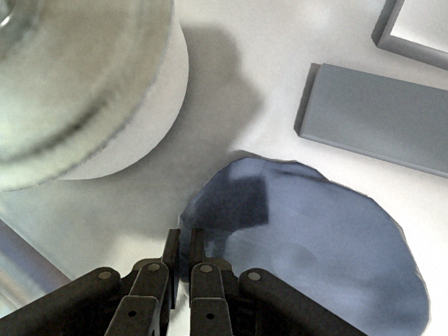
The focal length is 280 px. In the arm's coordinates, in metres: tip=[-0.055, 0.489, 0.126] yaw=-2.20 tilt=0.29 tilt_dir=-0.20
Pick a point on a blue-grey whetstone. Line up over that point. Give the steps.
Blue-grey whetstone: at (421, 139)
Going straight down, the gripper lands at: (197, 231)
Error right in the image ≈ 0.140 m
Error up in the image ≈ 0.062 m
Image right, in the arm's axes = (cos(yaw), sin(yaw)) = (cos(-2.20), sin(-2.20)) = (-0.589, -0.808)
Image up, in the arm's axes = (-sin(yaw), cos(yaw)) = (0.808, -0.589)
Move = error right × image right + error up × image up = 0.140 × (-0.589, -0.808) + 0.062 × (0.808, -0.589) = (-0.032, -0.150) m
Target = tip + move = (-0.055, 0.489) + (-0.032, -0.150) = (-0.087, 0.339) m
Distance to move = √((-0.032)² + (-0.150)²) = 0.153 m
Lined up before moving (within 0.02 m)? 0.153 ≥ 0.02, so no
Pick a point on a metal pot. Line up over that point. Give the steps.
Metal pot: at (106, 162)
Going straight down, the gripper lands at: (197, 231)
Error right in the image ≈ -0.048 m
Error up in the image ≈ 0.047 m
Image right, in the arm's axes = (cos(yaw), sin(yaw)) = (cos(-2.20), sin(-2.20)) = (-0.589, -0.808)
Image up, in the arm's axes = (-sin(yaw), cos(yaw)) = (0.808, -0.589)
Move = error right × image right + error up × image up = -0.048 × (-0.589, -0.808) + 0.047 × (0.808, -0.589) = (0.066, 0.011) m
Target = tip + move = (-0.055, 0.489) + (0.066, 0.011) = (0.011, 0.500) m
Distance to move = √(0.066² + 0.011²) = 0.067 m
Lined up before moving (within 0.02 m)? 0.067 ≥ 0.02, so no
